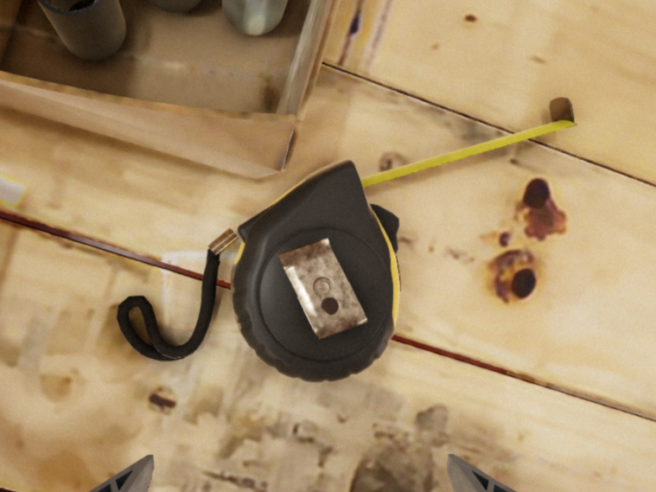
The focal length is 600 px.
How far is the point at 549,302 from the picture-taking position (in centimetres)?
29.9

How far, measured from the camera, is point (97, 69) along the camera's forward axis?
25.4 centimetres

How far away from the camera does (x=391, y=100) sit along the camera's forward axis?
28.4cm

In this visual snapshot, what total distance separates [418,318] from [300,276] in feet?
0.253

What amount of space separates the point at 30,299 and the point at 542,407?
240 millimetres

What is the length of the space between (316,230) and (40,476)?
157 mm

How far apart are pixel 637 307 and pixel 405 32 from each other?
0.177 m

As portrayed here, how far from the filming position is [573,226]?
0.991 ft

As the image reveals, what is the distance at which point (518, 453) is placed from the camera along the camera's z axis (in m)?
0.293

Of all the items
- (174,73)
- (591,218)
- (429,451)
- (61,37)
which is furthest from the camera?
(591,218)

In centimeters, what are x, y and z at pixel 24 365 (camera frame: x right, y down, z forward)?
(-12.9, 5.1, 24.7)

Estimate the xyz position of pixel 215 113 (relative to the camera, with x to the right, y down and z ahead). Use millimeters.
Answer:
(-29, -34, 155)

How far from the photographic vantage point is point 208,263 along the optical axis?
0.798 feet

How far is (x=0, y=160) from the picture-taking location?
9.73 inches

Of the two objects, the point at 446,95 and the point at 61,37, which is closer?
the point at 61,37

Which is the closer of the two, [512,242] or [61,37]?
[61,37]

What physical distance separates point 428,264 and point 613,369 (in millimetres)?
108

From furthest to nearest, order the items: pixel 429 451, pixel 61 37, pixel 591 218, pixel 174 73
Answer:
pixel 591 218 → pixel 429 451 → pixel 174 73 → pixel 61 37

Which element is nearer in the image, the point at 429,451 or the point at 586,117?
the point at 429,451

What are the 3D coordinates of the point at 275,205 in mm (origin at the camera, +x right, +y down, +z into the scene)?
(-21, -16, 241)

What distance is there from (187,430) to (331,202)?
0.388 feet

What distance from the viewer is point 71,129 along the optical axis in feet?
0.831

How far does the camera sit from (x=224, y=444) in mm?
264
